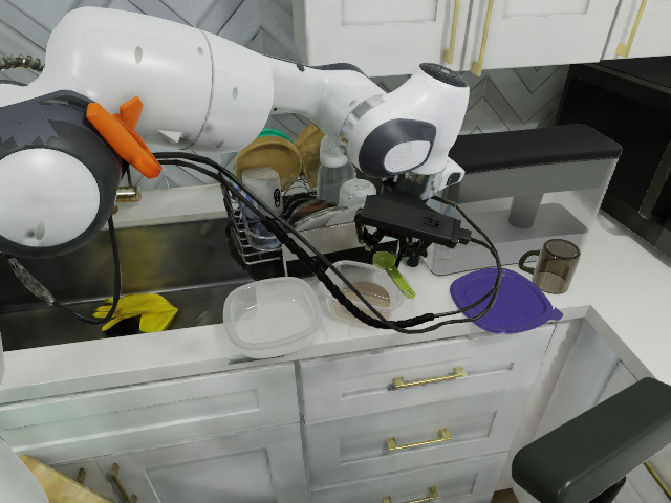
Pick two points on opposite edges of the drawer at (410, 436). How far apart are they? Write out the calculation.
Actual size ≈ 52.5 cm
Edge pixels: (306, 451), (519, 421)
Apparent size = sqrt((519 - 306)^2 + (451 - 421)^2) = 215 px
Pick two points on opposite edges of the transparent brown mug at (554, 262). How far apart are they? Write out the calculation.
Actual size ≈ 10.8 cm
Edge pixels: (534, 283), (573, 244)
Apparent size = sqrt((573 - 534)^2 + (283 - 244)^2) = 55 px
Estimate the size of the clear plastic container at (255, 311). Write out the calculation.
Actual size ≈ 17.0 cm
Edge pixels: (225, 329), (320, 305)
Apparent size = sqrt((320 - 225)^2 + (329 - 305)^2) = 98 px
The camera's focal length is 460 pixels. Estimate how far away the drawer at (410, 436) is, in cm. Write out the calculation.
Depth = focal length * actual size / apparent size = 460 * 52.5 / 215 = 112.3 cm
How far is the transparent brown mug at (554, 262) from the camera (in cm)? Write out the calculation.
Depth = focal length * actual size / apparent size = 460 * 10.8 / 55 = 90.3 cm
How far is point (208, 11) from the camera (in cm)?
104.6
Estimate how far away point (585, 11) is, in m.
0.869
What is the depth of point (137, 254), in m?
1.215
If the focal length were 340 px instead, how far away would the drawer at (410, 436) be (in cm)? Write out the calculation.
Depth = focal length * actual size / apparent size = 340 * 52.5 / 215 = 83.0 cm
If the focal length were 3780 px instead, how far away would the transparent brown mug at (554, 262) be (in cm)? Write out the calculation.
Depth = focal length * actual size / apparent size = 3780 * 10.8 / 55 = 742.3 cm
